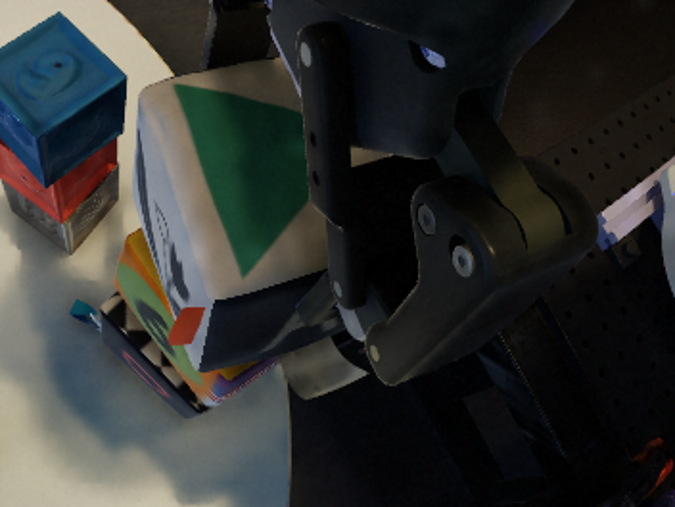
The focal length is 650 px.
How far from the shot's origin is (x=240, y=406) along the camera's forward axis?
40.2 centimetres

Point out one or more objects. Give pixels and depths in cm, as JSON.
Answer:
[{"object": "grey block", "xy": [102, 198], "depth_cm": 39.4}, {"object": "dark blue block", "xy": [43, 108], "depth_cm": 26.4}]

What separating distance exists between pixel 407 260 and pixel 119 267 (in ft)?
0.557

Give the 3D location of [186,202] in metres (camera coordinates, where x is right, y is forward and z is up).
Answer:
(-0.043, 0.182, 0.015)

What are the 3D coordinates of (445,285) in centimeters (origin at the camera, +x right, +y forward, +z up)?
(1.9, 11.1, -0.6)

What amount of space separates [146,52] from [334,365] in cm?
33.4

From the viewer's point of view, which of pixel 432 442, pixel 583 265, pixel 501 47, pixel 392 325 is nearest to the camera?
pixel 501 47

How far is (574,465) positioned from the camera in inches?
16.97

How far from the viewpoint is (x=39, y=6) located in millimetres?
461

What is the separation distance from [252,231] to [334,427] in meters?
1.039

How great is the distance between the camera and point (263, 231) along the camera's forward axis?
0.183m

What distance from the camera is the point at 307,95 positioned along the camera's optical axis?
128 millimetres

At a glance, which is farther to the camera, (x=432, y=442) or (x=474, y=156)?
(x=432, y=442)

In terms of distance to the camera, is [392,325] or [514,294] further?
[392,325]

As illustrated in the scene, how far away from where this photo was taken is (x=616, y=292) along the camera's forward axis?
47.9 cm

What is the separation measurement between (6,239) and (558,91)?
477 mm

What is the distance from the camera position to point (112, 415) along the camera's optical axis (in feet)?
1.227

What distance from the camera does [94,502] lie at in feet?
1.155
